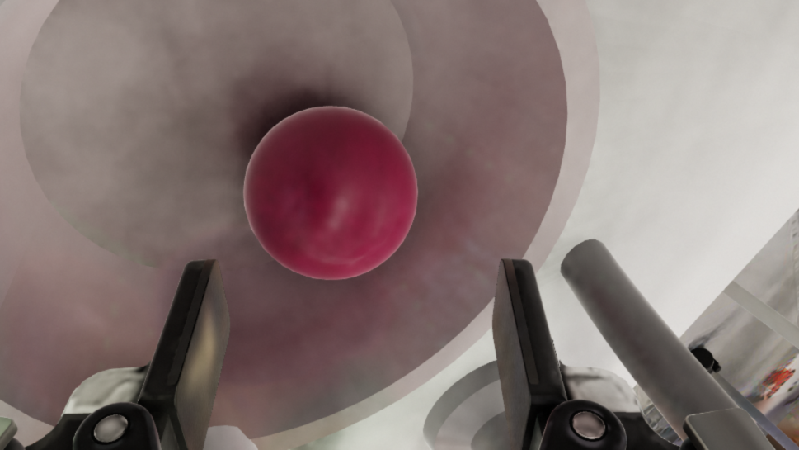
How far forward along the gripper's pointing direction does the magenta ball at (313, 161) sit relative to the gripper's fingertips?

3.3 centimeters

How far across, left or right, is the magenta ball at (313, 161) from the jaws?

left: 1.3 centimeters

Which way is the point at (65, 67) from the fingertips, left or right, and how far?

left: 7.4 centimeters

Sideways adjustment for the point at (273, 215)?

left: 2.4 centimeters

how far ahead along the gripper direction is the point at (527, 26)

4.2 centimeters

